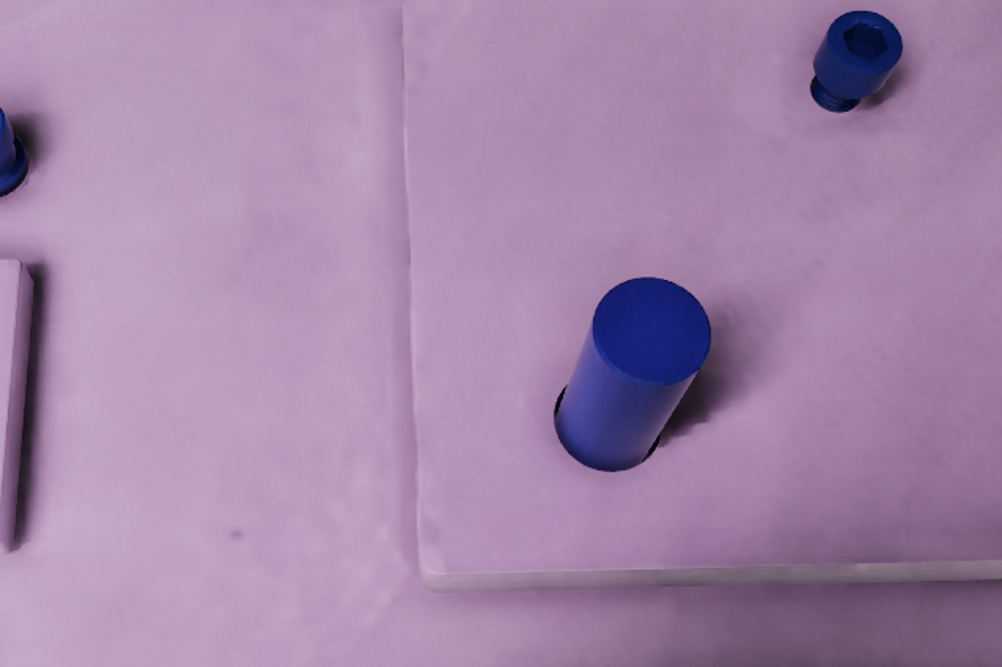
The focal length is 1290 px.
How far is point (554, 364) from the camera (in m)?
0.206
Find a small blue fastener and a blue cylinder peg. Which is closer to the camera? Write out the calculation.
Small blue fastener: pixel (854, 60), depth: about 21.0 cm
Blue cylinder peg: pixel (642, 384), depth: about 16.7 cm
Comparison: 16.7 < 21.0
Answer: blue cylinder peg
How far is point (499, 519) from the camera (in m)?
0.197
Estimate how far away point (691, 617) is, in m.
0.206
